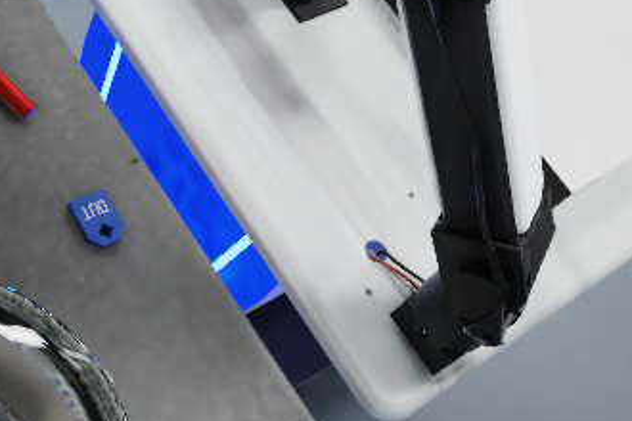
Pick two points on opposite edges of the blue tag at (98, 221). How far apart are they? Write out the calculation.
Actual size ≈ 4.0 cm
Edge pixels: (85, 197), (111, 244)
Apparent size = √((111 − 85)² + (244 − 197)²) = 54 px
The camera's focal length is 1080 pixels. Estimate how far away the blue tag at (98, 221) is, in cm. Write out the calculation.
Distance = focal length × actual size ÷ apparent size = 1080 × 4.0 ÷ 54 = 80.0 cm
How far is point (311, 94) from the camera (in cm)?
90.3
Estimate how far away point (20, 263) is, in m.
0.738
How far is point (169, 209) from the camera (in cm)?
80.1
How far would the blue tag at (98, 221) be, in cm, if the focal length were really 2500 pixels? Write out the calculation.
Distance = focal length × actual size ÷ apparent size = 2500 × 4.0 ÷ 54 = 185.2 cm
